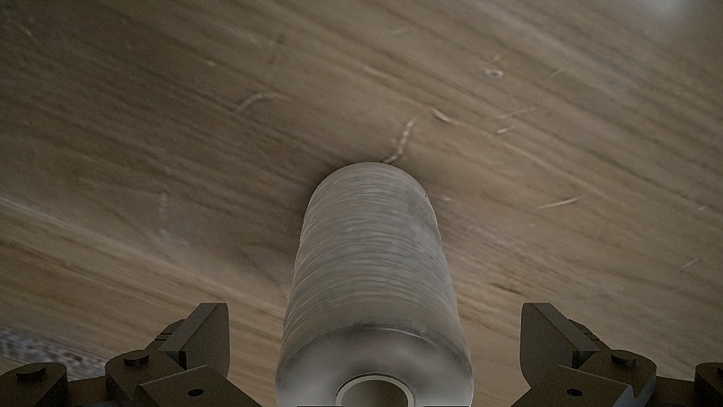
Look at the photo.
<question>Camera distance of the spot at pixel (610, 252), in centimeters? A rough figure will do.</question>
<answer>Estimated at 23 cm.</answer>
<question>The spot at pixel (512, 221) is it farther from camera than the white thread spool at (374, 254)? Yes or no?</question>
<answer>yes</answer>
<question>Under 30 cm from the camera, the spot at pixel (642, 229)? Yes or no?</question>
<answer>yes</answer>
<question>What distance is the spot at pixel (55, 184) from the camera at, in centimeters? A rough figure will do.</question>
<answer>I'd say 22 cm.</answer>
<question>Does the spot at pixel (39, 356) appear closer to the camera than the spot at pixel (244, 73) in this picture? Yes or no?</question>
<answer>no</answer>
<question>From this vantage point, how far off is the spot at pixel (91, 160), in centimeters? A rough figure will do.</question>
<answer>About 21 cm.</answer>
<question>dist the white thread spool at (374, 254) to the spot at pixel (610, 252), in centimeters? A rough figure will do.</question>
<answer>Approximately 13 cm.</answer>
